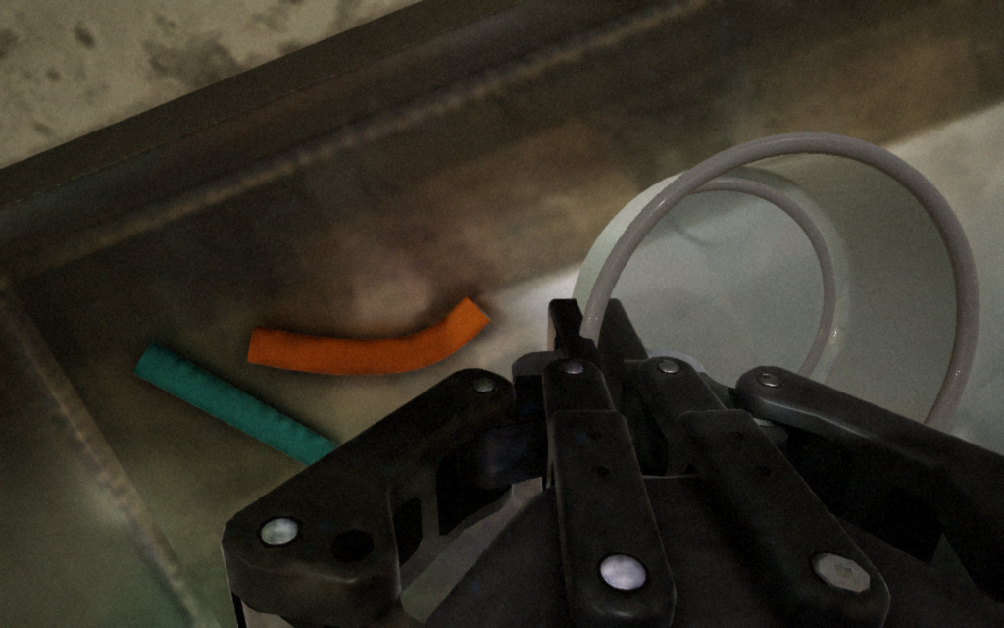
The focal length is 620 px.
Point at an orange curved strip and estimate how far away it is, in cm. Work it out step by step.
Pixel: (412, 345)
Opposite edges: (247, 361), (484, 326)
Span in the image = sqrt((484 - 247)**2 + (361 - 326)**2) = 240 px
Physical span ~ 10.4 cm
Distance = focal length * physical span / span in the image = 620 * 10.4 / 240 = 26.9 cm
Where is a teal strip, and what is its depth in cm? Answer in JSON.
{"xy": [279, 429], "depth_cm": 28.1}
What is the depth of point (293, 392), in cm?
28.4
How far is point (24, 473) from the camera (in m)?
0.245
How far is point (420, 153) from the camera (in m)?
0.263
